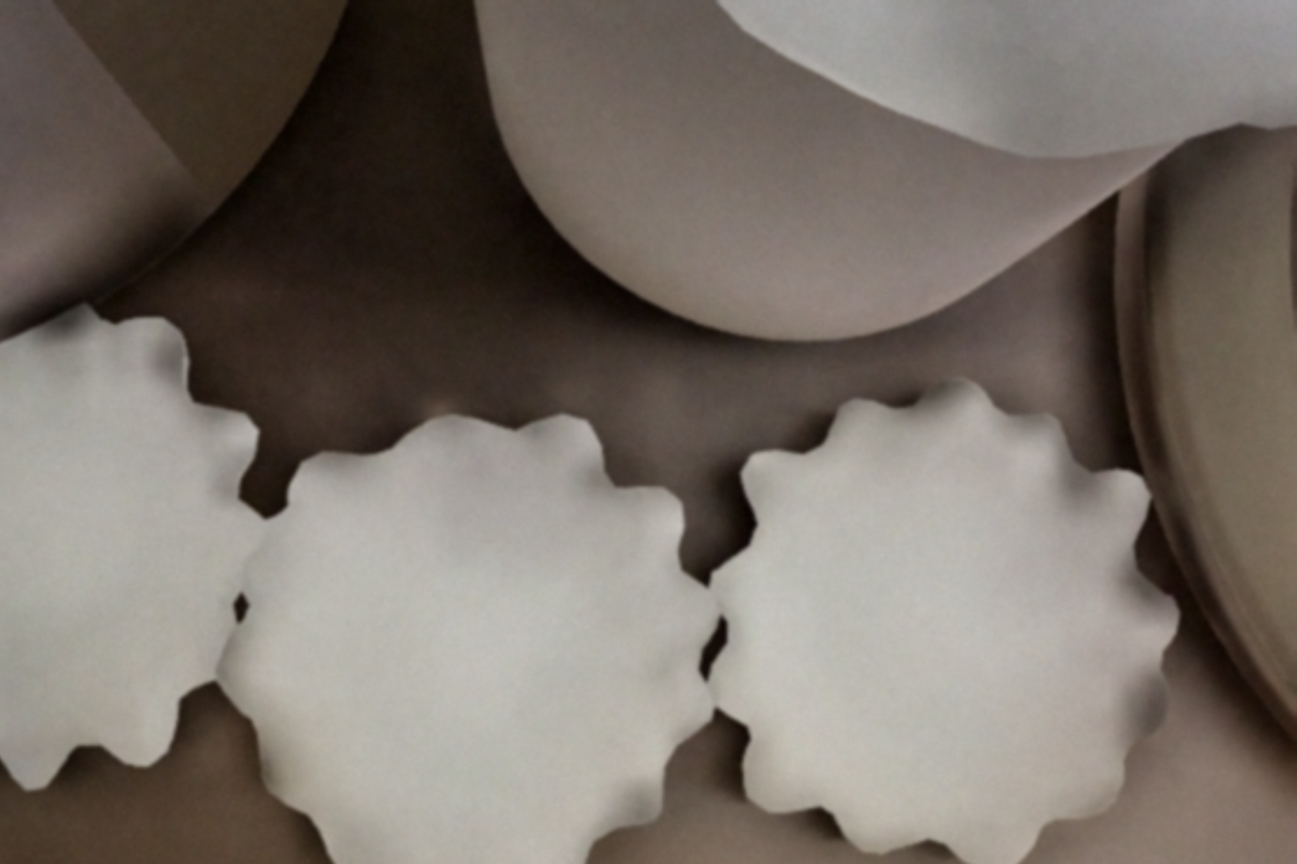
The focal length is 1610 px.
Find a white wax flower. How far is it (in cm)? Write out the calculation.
Position in the image: (953, 654)
Edges: (908, 845), (983, 391)
Size in the image = sqrt((983 - 908)**2 + (845 - 391)**2) = 460 px
Real size ~ 2.9 cm
Distance from the camera = focal length * real size / size in the image = 1610 * 2.9 / 460 = 10.2 cm
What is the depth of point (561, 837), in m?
0.102
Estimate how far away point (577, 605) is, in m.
0.103
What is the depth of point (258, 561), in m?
0.102
